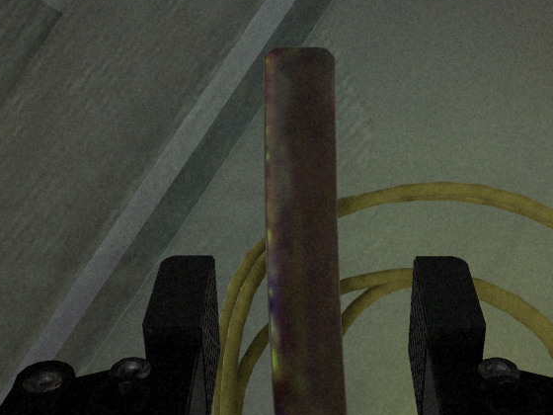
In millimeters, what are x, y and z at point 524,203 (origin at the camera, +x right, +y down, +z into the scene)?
(46, -1, 158)

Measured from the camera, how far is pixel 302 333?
152 mm

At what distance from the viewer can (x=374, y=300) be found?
16.3 cm

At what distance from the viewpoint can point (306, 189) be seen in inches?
6.04

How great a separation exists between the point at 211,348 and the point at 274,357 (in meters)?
0.03

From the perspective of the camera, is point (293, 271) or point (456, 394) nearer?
point (456, 394)

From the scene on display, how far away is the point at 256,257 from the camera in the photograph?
0.533 ft

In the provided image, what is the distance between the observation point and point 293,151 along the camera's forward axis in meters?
0.15

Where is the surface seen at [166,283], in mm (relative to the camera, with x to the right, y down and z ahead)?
(-16, 11, 125)

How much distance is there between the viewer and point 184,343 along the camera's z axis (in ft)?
0.38

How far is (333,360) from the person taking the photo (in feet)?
0.50

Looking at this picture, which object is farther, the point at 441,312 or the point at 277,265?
the point at 277,265

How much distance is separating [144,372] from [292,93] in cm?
6.4

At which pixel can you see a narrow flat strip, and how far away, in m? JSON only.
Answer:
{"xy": [289, 163], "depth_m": 0.154}

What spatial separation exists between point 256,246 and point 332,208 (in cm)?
1.8

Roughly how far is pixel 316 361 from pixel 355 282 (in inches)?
0.70

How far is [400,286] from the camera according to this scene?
0.16 meters
